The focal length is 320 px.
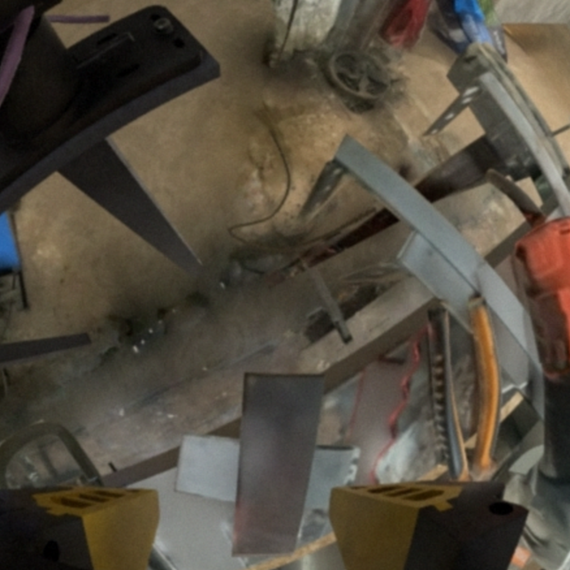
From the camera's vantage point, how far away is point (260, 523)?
15.1cm

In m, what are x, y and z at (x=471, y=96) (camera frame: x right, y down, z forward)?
(0.183, -0.171, 0.235)

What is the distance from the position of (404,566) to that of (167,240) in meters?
0.487

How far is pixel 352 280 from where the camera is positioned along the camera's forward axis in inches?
10.90

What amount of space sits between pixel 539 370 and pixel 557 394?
0.166 feet

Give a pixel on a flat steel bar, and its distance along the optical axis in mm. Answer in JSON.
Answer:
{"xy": [469, 262], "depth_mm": 186}

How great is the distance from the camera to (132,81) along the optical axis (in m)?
0.140

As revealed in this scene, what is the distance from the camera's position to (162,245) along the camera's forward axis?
477 millimetres

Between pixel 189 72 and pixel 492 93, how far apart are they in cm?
25.1

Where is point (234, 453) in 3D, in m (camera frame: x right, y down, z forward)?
(-0.024, 0.091, 0.157)

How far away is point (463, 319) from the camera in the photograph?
183mm

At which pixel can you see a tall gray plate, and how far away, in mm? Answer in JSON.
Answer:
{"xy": [272, 489], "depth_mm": 154}

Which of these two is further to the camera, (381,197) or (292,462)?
(381,197)

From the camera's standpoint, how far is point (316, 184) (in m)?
0.209

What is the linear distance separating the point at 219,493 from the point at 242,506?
1.5cm

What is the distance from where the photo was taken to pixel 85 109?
13.5 centimetres

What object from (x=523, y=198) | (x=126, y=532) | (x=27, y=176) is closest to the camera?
(x=126, y=532)

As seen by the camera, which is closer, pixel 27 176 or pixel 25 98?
pixel 25 98

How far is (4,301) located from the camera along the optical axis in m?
0.847
